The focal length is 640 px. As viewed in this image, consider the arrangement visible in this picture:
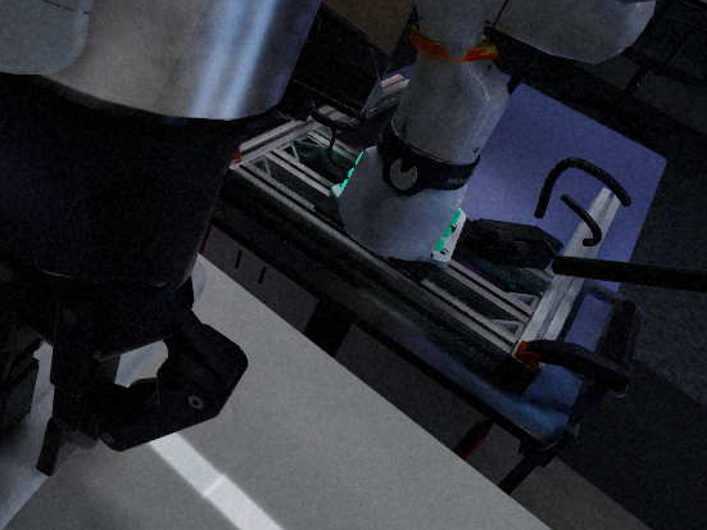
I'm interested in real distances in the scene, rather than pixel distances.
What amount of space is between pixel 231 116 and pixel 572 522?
184.4 cm

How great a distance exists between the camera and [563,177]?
136.4 centimetres

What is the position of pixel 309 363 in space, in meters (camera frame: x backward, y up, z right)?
(-0.561, -0.087, -0.039)

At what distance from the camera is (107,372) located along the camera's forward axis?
225 mm

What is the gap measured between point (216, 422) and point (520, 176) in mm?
960

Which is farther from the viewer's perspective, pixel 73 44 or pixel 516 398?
pixel 516 398

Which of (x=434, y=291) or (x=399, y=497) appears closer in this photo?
(x=399, y=497)

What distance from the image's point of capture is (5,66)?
11.4 cm

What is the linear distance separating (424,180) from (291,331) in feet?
0.925

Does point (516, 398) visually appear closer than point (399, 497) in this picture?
No

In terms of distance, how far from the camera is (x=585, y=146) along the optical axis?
1.556 metres

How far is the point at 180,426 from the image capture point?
204 mm

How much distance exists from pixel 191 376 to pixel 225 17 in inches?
4.39

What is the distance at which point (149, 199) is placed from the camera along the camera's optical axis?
0.504ft

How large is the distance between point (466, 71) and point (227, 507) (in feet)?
1.658

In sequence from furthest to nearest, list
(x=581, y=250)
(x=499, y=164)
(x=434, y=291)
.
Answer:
(x=499, y=164) → (x=581, y=250) → (x=434, y=291)

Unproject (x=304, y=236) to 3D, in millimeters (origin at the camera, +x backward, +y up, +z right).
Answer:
(-842, 37, -66)

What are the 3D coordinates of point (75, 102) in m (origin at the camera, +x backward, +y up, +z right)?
(-0.140, 0.038, -0.064)

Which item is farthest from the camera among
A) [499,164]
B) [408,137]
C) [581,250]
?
[499,164]

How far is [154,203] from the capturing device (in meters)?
0.155

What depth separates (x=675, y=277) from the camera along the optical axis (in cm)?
72.3

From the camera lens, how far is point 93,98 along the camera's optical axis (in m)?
0.136

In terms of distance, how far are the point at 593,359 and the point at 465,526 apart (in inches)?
12.44
